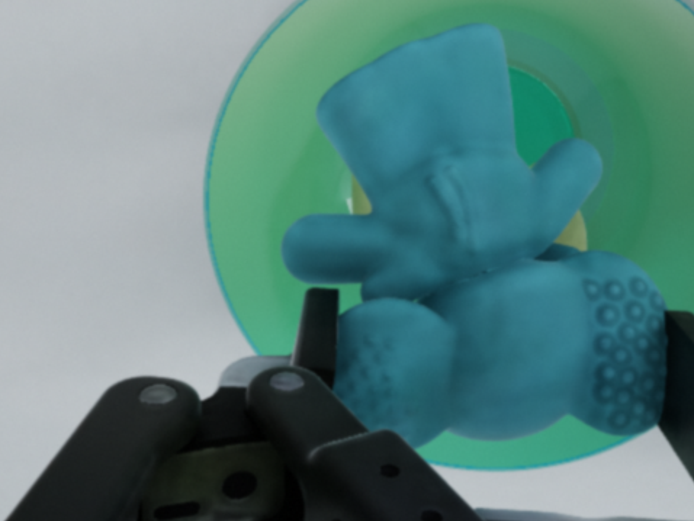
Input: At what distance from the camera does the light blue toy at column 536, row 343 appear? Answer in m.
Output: 0.15 m
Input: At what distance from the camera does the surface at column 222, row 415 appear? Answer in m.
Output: 0.12 m
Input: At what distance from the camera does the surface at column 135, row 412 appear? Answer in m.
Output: 0.11 m
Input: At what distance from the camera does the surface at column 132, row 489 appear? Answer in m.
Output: 0.10 m
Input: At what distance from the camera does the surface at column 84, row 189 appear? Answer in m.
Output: 0.32 m
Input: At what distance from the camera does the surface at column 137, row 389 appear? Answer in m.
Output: 0.11 m
